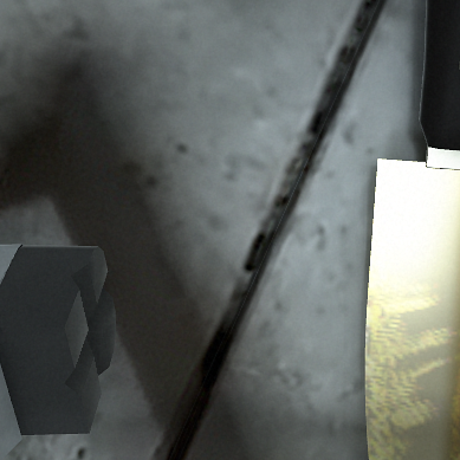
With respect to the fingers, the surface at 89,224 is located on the left.
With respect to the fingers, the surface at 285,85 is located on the left.
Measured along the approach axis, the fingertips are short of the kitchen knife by 3.6 cm.
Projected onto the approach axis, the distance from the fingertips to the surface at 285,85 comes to 5.0 cm.
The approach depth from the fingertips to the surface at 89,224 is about 4.0 cm.
